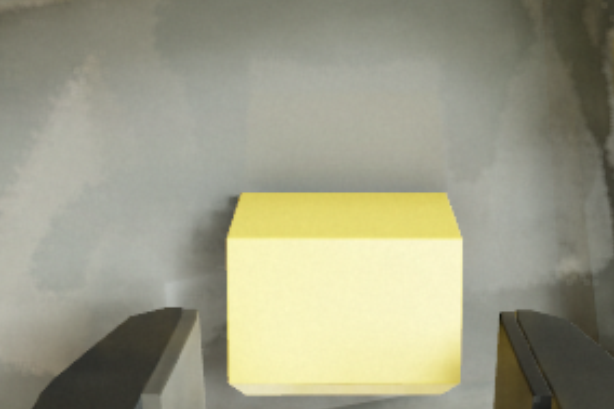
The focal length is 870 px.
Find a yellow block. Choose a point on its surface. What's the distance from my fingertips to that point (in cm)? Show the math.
Where the fingertips would meet: at (348, 366), depth ≈ 15.6 cm
Yellow block: at (344, 273), depth ≈ 14.9 cm
Forward = object depth − fingertip depth = 14.9 − 15.6 = -0.7 cm
Right of the fingertips ≈ -0.1 cm
Down from the fingertips ≈ -1.6 cm
Distance = √(forward² + right² + down²) = √((-0.7)² + (-0.1)² + (-1.6)²) = 1.7 cm
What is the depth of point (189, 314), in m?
0.15
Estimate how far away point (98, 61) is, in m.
0.15
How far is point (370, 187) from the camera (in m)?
0.17
